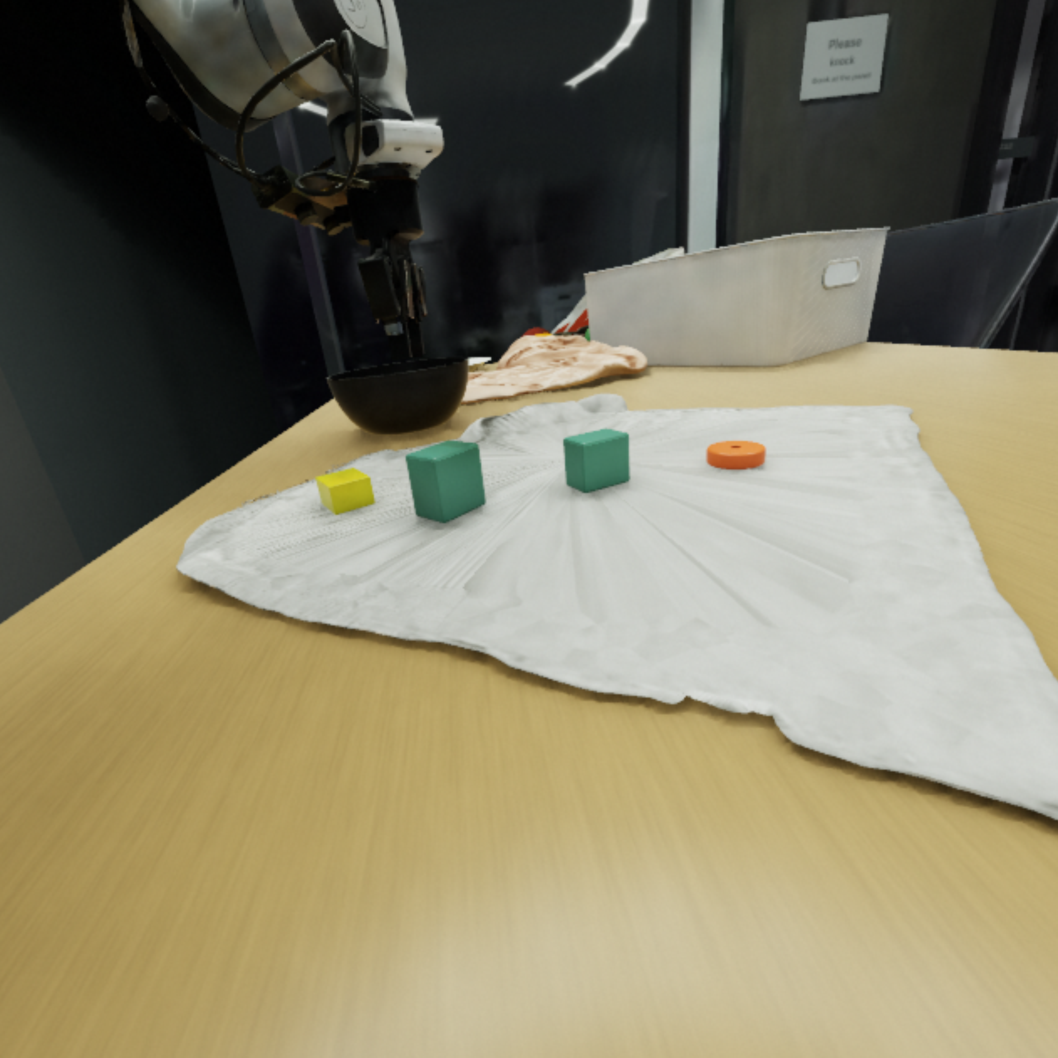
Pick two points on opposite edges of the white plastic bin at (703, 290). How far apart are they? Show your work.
Real span ~ 16.4 cm
Opposite edges: (734, 244), (751, 366)
Apparent span = sqrt((751 - 734)**2 + (366 - 244)**2) = 123 px
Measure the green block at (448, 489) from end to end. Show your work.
Real span ~ 4.9 cm
Opposite edges: (440, 443), (453, 519)
Apparent span = sqrt((453 - 440)**2 + (519 - 443)**2) = 77 px
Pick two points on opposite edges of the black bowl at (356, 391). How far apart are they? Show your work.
Real span ~ 14.5 cm
Opposite edges: (338, 406), (465, 390)
Apparent span = sqrt((465 - 338)**2 + (406 - 390)**2) = 128 px
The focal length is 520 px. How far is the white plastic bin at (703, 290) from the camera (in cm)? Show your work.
Depth = focal length * real span / apparent span = 520 * 16.4 / 123 = 69.3 cm
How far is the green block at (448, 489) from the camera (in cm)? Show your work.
Depth = focal length * real span / apparent span = 520 * 4.9 / 77 = 33.1 cm
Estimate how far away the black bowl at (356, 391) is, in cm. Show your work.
Depth = focal length * real span / apparent span = 520 * 14.5 / 128 = 58.9 cm
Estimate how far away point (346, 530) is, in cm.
32.6
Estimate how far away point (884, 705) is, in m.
0.14
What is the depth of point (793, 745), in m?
0.14
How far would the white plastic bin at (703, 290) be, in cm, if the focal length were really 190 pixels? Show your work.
Depth = focal length * real span / apparent span = 190 * 16.4 / 123 = 25.3 cm
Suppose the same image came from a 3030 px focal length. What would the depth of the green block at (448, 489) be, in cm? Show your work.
Depth = focal length * real span / apparent span = 3030 * 4.9 / 77 = 192.8 cm
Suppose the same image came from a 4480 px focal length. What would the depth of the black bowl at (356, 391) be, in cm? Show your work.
Depth = focal length * real span / apparent span = 4480 * 14.5 / 128 = 507.5 cm
